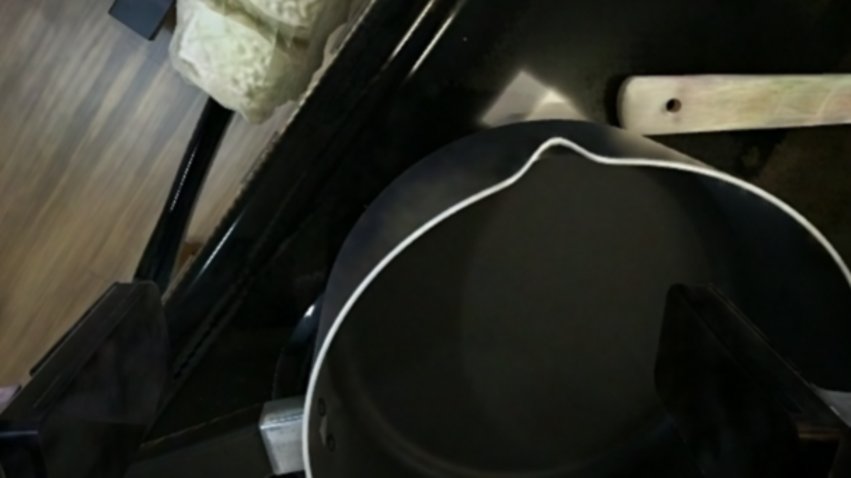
Question: Side of the wooden spatula with respect to the end effector: left or right?
1. right
2. left
Answer: 1. right

Question: How far forward of the tool tip is the wooden spatula, along the tool axis?
1. 0.177 m
2. 0.321 m
Answer: 1. 0.177 m

Question: Horizontal alignment with the long black bar located at [170, 219] requires moving which way, left or right?
1. left
2. right
Answer: 1. left

Question: Work out how far the long black bar located at [170, 219] is from the camera's viewpoint.
1. 0.657 m
2. 0.370 m
Answer: 2. 0.370 m

Question: Tell me the along-axis distance from the gripper's tips to the point at [725, 241].
1. 0.090 m
2. 0.157 m
Answer: 2. 0.157 m

Question: To get the tool pointing straight at the point at [518, 302], which way do I go and by how much?
1. 0.053 m right, 0.086 m down
2. 0.053 m right, 0.086 m up
3. 0.053 m left, 0.086 m down
4. 0.053 m left, 0.086 m up
Answer: 1. 0.053 m right, 0.086 m down

Question: move needed by the fingertips to reach the point at [196, 3], gripper frame
1. 0.109 m right, 0.048 m up, 0.230 m forward
2. 0.109 m left, 0.048 m down, 0.230 m forward
3. 0.109 m left, 0.048 m up, 0.230 m forward
4. 0.109 m right, 0.048 m down, 0.230 m forward
Answer: 3. 0.109 m left, 0.048 m up, 0.230 m forward

